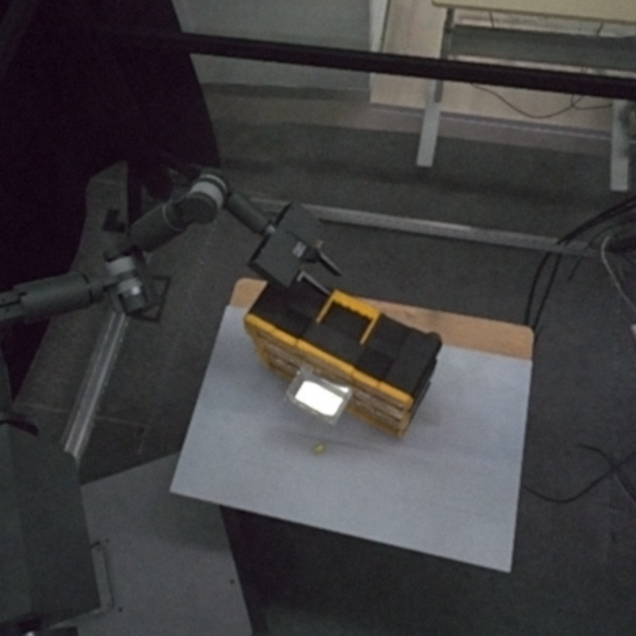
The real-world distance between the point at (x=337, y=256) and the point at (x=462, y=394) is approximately 1.04 metres.
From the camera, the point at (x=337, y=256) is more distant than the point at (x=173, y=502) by 0.66 metres.
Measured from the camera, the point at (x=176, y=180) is 2.64 metres away.
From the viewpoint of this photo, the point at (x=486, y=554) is 1.38 metres away.
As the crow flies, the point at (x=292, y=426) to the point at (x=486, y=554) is 0.53 metres.
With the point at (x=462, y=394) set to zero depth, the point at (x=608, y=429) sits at 0.56 metres.
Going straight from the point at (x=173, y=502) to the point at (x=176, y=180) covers 1.42 metres.
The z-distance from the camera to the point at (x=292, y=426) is 1.52 metres.
